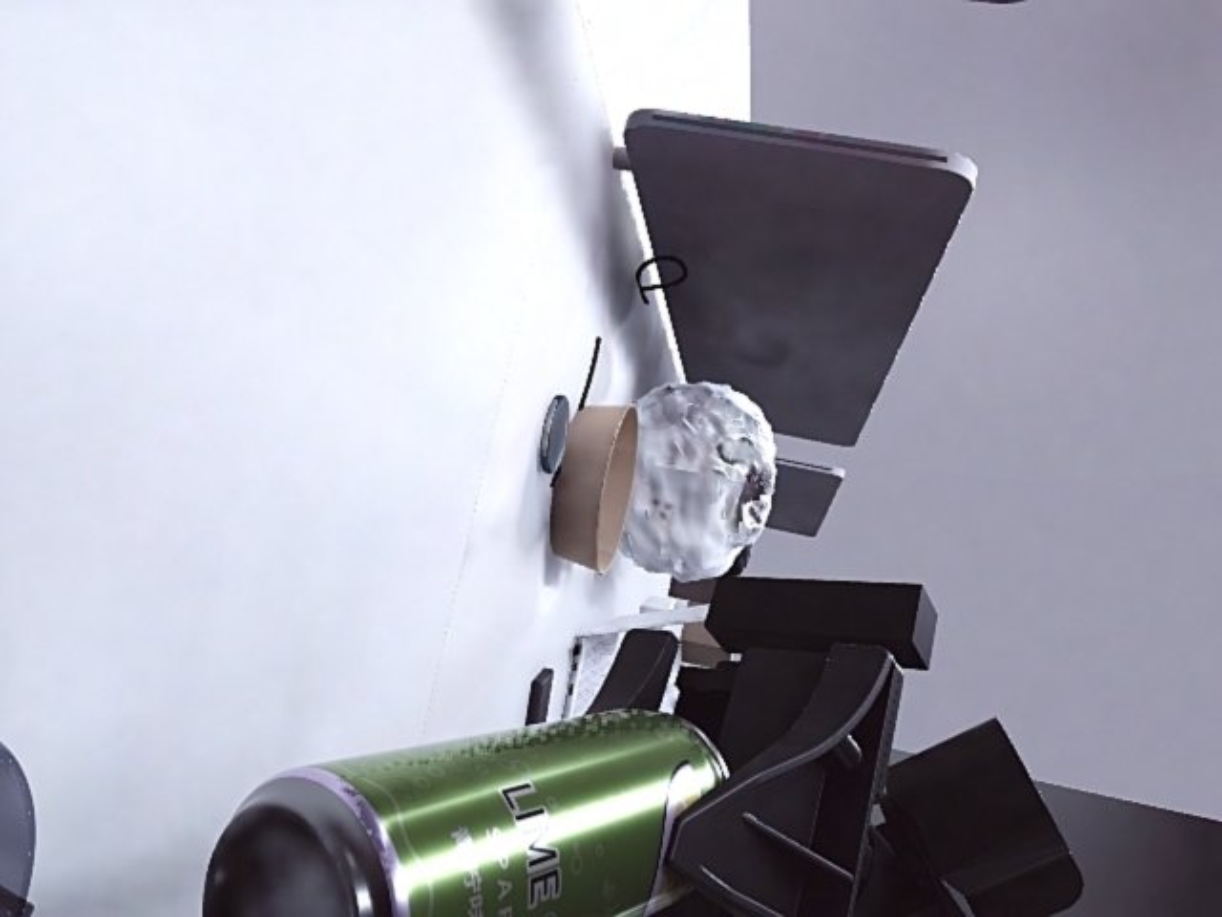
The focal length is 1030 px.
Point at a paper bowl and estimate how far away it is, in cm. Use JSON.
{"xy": [611, 470], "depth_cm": 118.1}
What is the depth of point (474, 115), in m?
0.64
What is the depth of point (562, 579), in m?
1.15
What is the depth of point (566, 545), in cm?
104.5
